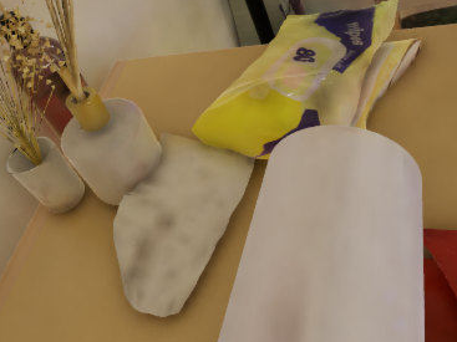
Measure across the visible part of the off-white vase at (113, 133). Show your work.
Actual span ≈ 7.5 cm
Edges: (73, 166), (141, 112)
Apparent span = √((141 − 73)² + (166 − 112)²) = 87 px
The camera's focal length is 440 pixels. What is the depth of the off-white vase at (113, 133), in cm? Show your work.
Distance from the camera = focal length × actual span / apparent span = 440 × 7.5 / 87 = 37.9 cm
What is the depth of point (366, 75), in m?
0.42
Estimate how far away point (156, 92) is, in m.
0.53
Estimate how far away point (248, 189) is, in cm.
39.8
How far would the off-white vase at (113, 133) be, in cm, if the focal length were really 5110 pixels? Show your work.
Distance from the camera = focal length × actual span / apparent span = 5110 × 7.5 / 87 = 440.5 cm
